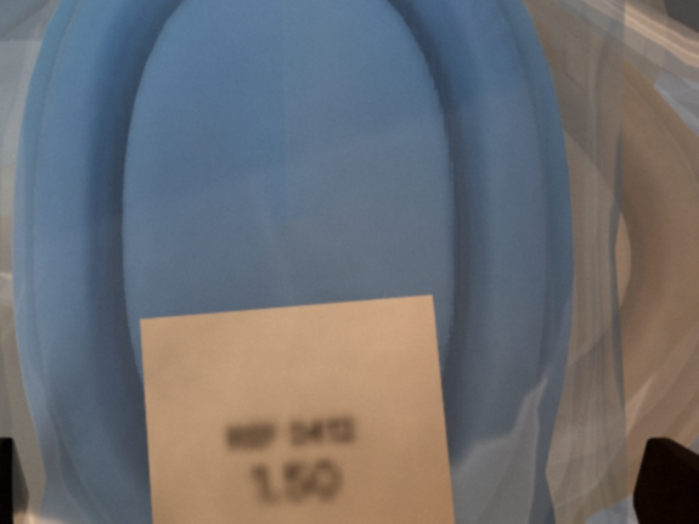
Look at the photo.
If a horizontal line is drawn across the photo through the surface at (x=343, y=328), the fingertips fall below it.
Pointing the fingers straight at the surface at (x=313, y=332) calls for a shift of 0.2 centimetres to the left and 2.1 centimetres up.
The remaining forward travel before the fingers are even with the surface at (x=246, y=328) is 0.7 centimetres.
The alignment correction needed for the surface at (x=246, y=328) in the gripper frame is 1.3 centimetres to the left and 2.2 centimetres up.
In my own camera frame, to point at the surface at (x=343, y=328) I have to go up.
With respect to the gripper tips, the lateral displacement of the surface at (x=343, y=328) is 0.2 centimetres to the right.
